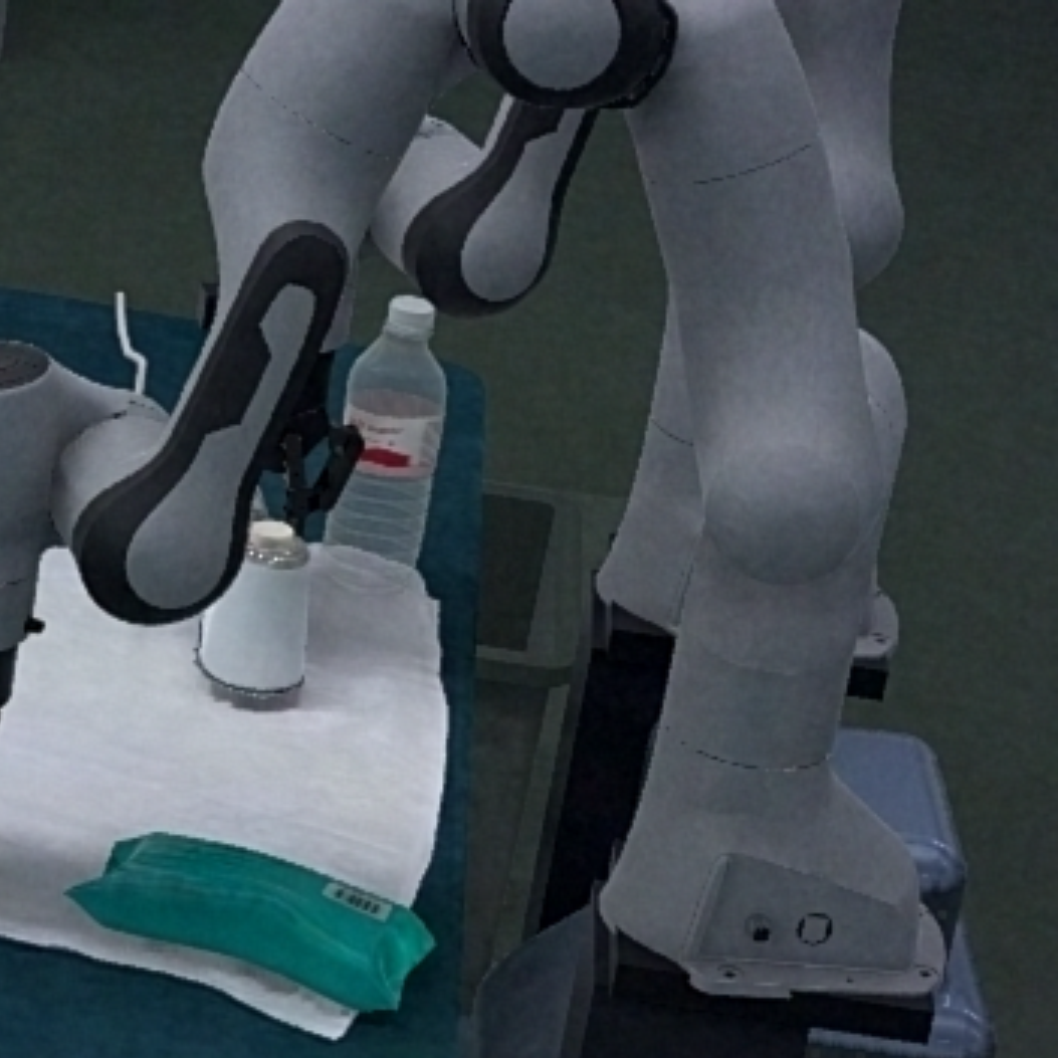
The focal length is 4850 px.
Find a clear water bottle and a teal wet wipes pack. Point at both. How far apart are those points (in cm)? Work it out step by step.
Clear water bottle: at (402, 393), depth ≈ 342.3 cm
Teal wet wipes pack: at (167, 884), depth ≈ 297.8 cm
Gap across the image ≈ 36.3 cm
Depth gap = 342.3 − 297.8 = 44.5 cm
Distance = √(gap across the image² + depth gap²) = √(36.3² + 44.5²) = 57.4 cm
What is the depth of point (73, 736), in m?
3.237
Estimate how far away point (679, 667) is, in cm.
302.1
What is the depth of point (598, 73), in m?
2.782
